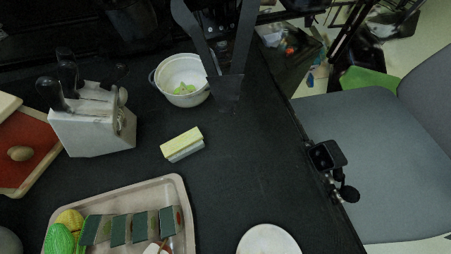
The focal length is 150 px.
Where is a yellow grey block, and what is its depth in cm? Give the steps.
Position in the image: (185, 153)
Edges: (169, 161), (203, 143)
Apparent span = sqrt((203 - 169)**2 + (161 - 143)**2) = 38 px
True span ~ 6.8 cm
Distance = focal length * true span / apparent span = 150 * 6.8 / 38 = 26.8 cm
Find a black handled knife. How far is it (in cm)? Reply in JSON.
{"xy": [48, 92], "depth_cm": 15.1}
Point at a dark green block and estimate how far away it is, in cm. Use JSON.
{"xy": [168, 217], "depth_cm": 22.0}
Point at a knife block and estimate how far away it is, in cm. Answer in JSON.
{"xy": [82, 138], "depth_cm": 23.4}
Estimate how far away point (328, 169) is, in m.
0.253
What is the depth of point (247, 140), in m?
0.311
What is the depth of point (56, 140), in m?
0.301
